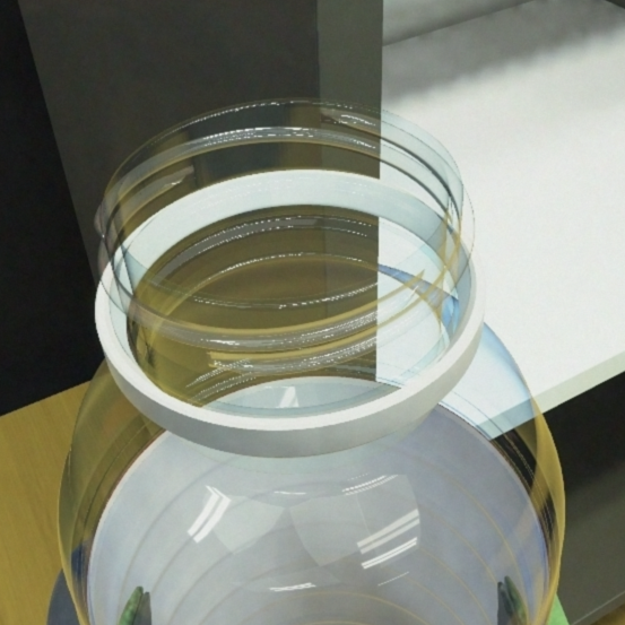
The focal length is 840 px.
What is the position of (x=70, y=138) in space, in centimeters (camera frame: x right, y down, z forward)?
(-12.9, -9.3, 44.7)

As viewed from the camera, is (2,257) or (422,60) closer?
(422,60)

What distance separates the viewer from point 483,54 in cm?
53.6

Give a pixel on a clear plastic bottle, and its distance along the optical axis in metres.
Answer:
[295,292], 0.131 metres

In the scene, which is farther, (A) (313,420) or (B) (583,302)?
(B) (583,302)

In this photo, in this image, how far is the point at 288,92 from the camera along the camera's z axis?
0.184 metres

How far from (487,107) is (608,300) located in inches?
6.65

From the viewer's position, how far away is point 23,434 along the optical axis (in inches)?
29.57

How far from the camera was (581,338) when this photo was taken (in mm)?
347

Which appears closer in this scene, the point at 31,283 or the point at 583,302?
the point at 583,302

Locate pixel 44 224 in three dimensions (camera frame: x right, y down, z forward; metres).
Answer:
(-0.229, -0.075, 0.715)

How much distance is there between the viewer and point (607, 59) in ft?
1.719

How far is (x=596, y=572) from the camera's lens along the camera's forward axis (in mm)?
491

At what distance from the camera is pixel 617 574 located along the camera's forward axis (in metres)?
0.489

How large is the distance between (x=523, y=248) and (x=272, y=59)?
0.766ft

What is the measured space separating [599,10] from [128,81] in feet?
1.314

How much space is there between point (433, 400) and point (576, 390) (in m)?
0.280

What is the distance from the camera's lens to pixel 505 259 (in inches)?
15.18
